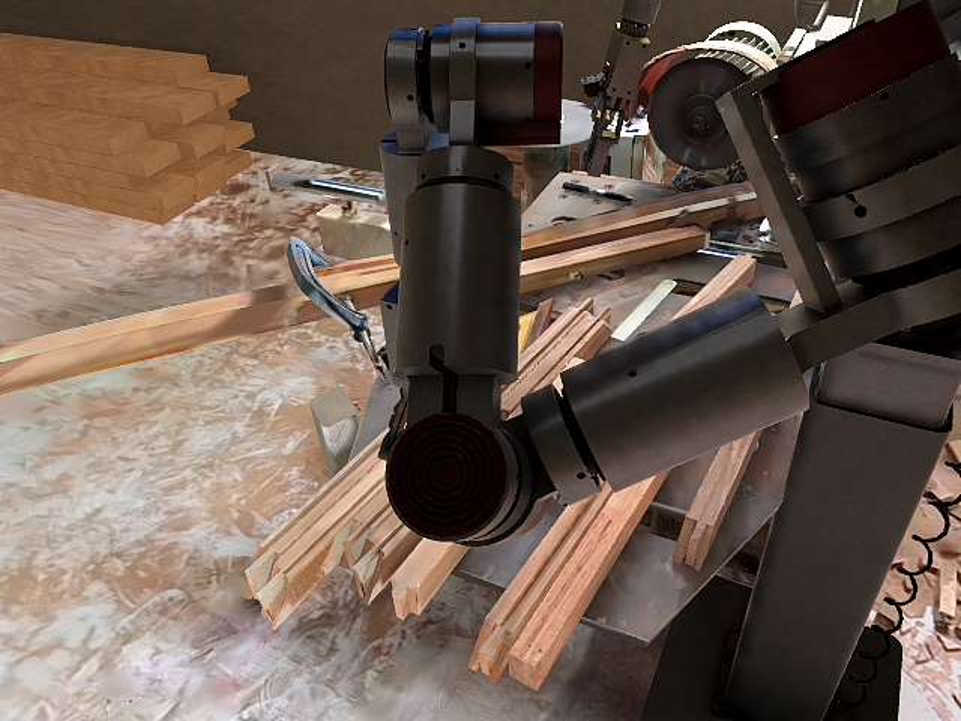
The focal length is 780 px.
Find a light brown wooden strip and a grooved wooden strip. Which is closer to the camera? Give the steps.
Light brown wooden strip: at (610, 251), depth ≈ 118.3 cm
Grooved wooden strip: at (284, 600), depth ≈ 72.9 cm
Depths: 72.9 < 118.3
Closer: grooved wooden strip
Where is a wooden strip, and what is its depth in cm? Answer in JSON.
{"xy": [530, 658], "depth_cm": 65.5}
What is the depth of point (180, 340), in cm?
107.8
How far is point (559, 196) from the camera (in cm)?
140.5
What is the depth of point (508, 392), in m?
0.93
